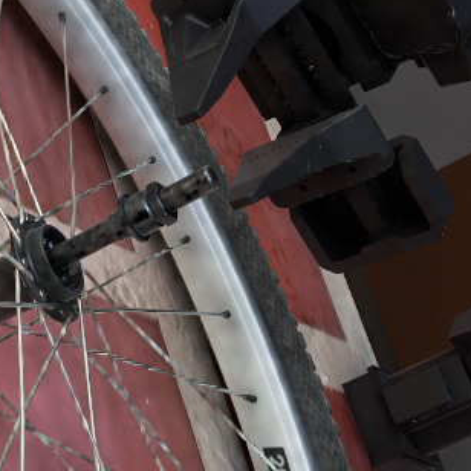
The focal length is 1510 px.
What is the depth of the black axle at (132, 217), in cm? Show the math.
Real span ≈ 1.9 cm
Opposite edges: (122, 194), (143, 242)
Apparent span = √((143 − 122)² + (242 − 194)²) = 52 px
Distance from the camera = focal length × real span / apparent span = 1510 × 1.9 / 52 = 55.2 cm
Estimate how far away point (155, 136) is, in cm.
82.1
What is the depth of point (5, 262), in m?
0.555
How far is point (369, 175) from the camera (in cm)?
61.0
